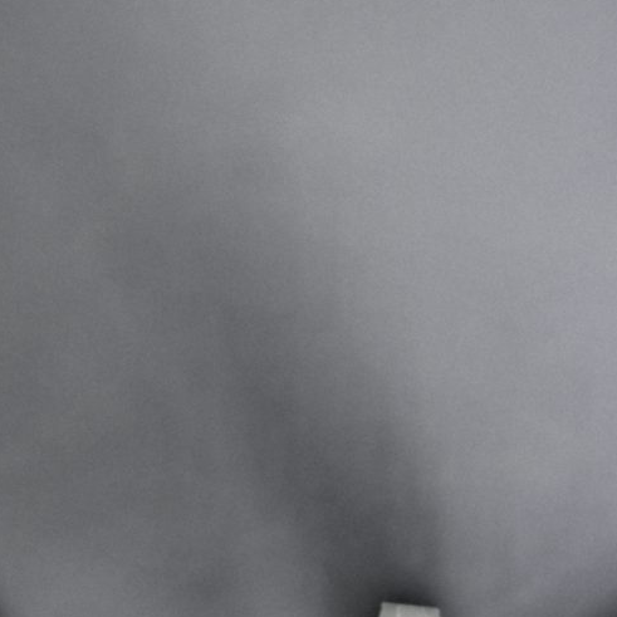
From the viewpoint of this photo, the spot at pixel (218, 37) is 11 centimeters away.
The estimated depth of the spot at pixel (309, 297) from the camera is 11 centimeters.
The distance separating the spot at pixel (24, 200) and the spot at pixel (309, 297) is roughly 5 centimeters.
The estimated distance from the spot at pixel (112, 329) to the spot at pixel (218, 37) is 5 centimeters.
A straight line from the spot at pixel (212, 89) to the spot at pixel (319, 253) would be 3 centimeters long.
